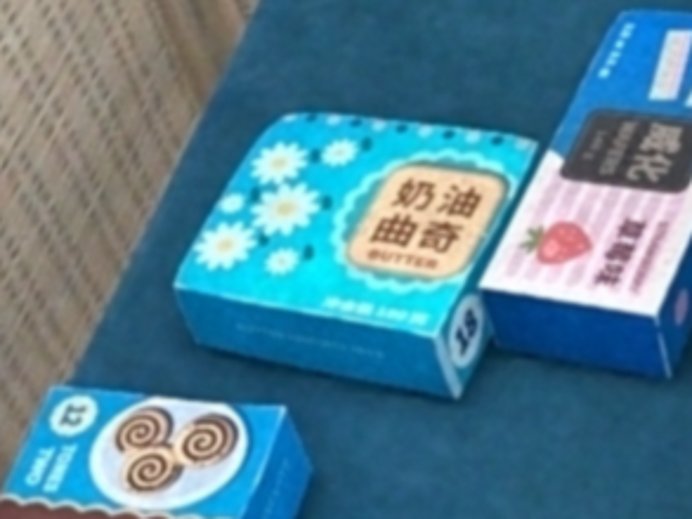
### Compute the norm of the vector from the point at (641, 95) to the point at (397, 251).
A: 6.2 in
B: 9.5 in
A

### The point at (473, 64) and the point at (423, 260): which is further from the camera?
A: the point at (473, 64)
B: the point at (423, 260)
A

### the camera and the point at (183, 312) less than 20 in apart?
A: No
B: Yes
A

